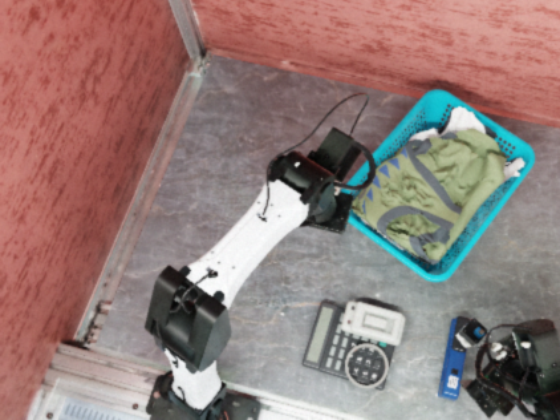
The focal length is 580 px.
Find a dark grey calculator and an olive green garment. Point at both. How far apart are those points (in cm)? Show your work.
Dark grey calculator: at (331, 338), depth: about 110.6 cm
Olive green garment: at (416, 211), depth: about 111.0 cm
Offset across the image: about 29.1 cm
Depth offset = 111.0 - 110.6 = 0.4 cm
Distance = sqrt(offset across the image^2 + depth offset^2) = sqrt(29.1^2 + 0.4^2) = 29.1 cm
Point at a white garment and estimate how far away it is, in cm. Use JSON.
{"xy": [461, 122], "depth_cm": 118.6}
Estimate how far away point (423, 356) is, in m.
1.106
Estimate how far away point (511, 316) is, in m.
1.135
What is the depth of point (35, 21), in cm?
82.9
